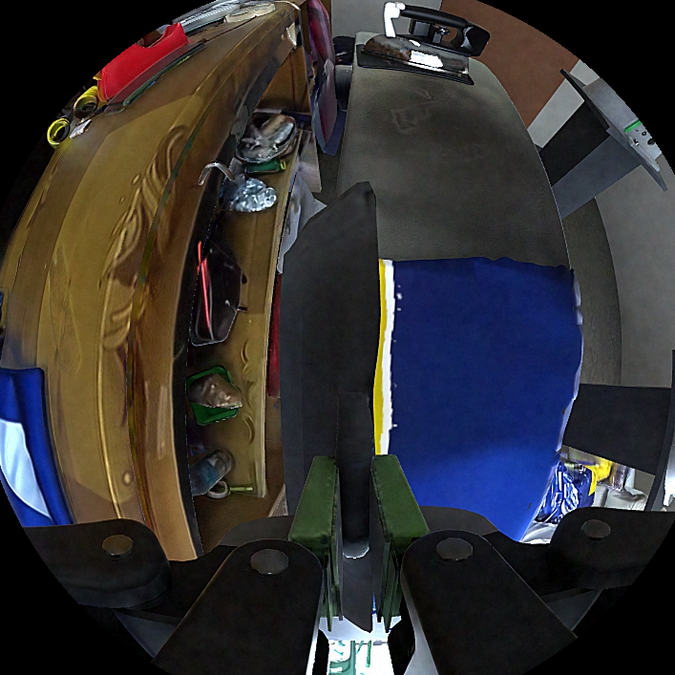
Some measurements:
Question: Which is nearer to the camera, would you say: the point at (509, 479) or the dark grey ironing board at pixel (455, 176)?
Answer: point at (509, 479)

Question: please estimate depth for the point at (346, 176)
Use mm. Number only.
Answer: 233

Question: Now find how far the point at (606, 432) is from the dark grey ironing board at pixel (455, 176). Use mm. Number only.
Answer: 439

Question: Please determine how far apart the point at (346, 176) and the point at (547, 523) are. Use mm. Number only.
Answer: 1500

